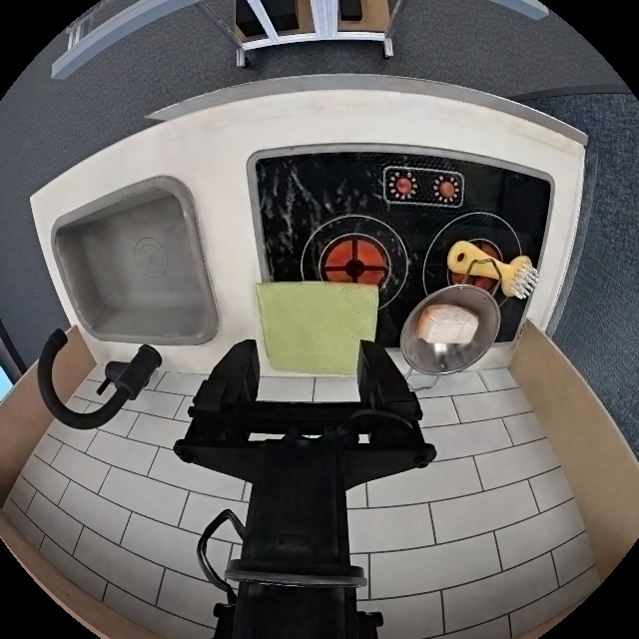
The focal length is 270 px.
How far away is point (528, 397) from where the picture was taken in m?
0.225

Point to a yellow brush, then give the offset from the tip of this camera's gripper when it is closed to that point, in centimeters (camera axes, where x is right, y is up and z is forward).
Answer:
(515, 282), offset (17.9, 5.3, 4.7)

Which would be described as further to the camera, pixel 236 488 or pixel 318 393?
pixel 318 393

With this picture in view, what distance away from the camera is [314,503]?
6.2 centimetres

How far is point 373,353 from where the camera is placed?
123 mm

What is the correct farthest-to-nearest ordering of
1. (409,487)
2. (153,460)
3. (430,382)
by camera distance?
(430,382) → (153,460) → (409,487)

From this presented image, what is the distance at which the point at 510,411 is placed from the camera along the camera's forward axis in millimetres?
222

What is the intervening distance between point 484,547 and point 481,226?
10.21 inches

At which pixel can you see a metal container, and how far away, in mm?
(418, 351), 246 mm

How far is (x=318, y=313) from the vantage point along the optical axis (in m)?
0.240

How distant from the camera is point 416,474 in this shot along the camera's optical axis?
0.608 feet

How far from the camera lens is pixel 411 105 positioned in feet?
0.484

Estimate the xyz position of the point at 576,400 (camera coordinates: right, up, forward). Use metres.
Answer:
(0.230, -0.073, 0.151)

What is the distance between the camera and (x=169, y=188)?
0.185 meters

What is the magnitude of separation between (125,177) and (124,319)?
20.1cm

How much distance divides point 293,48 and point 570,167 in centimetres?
86.8

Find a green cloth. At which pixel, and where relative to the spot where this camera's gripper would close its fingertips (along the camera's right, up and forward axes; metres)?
[320,319], offset (0.008, 0.019, 0.101)

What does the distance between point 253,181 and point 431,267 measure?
164 mm

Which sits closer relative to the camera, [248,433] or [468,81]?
[248,433]

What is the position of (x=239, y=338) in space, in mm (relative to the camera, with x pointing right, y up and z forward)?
(-84, -20, 271)
